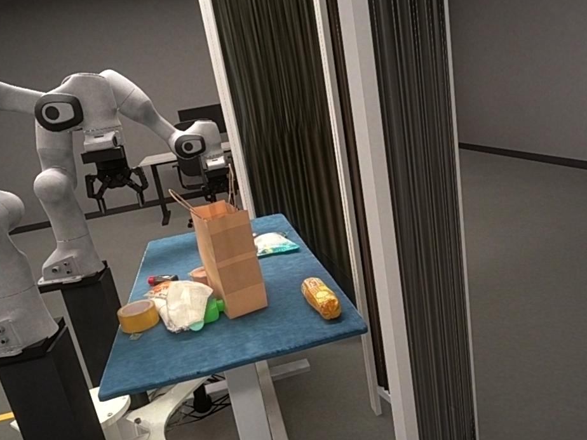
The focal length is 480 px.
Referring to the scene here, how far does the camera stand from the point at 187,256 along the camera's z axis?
5.935 ft

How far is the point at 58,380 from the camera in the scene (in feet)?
4.138

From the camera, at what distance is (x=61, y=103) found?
112.1 centimetres

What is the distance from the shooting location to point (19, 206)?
4.168 feet

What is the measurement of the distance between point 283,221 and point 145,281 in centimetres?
65.8

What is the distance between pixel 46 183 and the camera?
5.138 feet

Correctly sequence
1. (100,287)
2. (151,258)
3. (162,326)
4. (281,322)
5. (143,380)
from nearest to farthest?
(143,380) < (281,322) < (162,326) < (100,287) < (151,258)

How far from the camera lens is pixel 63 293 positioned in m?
1.714

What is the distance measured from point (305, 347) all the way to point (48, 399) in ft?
2.391

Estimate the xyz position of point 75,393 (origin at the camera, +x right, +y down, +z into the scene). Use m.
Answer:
(-0.602, 0.482, 1.335)

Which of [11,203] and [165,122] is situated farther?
[165,122]

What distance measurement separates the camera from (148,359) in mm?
1106

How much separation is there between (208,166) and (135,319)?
0.707 metres

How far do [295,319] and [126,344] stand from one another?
0.424 m

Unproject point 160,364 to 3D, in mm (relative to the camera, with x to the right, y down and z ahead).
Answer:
(-297, 323, 1071)

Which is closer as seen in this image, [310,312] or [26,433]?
[310,312]

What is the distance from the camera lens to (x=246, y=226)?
122.4 cm
